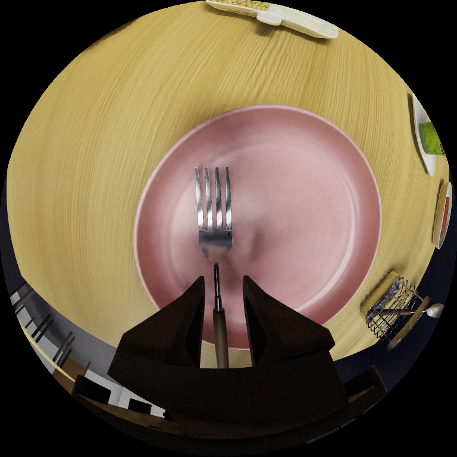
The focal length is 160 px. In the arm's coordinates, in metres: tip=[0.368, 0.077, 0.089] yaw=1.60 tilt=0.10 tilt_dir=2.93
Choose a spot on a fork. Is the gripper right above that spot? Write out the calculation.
Fork: pixel (207, 240)
Going straight down, the gripper lands at: (223, 271)
Error right in the picture ≈ -0.011 m
Error up in the picture ≈ 0.030 m
Picture right, in the arm's axes = (cos(yaw), sin(yaw)) = (cos(1.60), sin(1.60)) = (-0.029, 1.000)
Picture up, in the arm's axes = (-sin(yaw), cos(yaw)) = (-1.000, -0.029)
Move = error right * picture right + error up * picture up = -0.011 * (-0.029, 1.000) + 0.030 * (-1.000, -0.029) = (-0.030, -0.012) m
New position = tip + move = (0.368, 0.077) + (-0.030, -0.012) = (0.338, 0.065) m
Distance to move = sqrt((-0.030)^2 + (-0.012)^2) = 0.032 m
Lined up (within 0.02 m)? 0.032 >= 0.02, so no
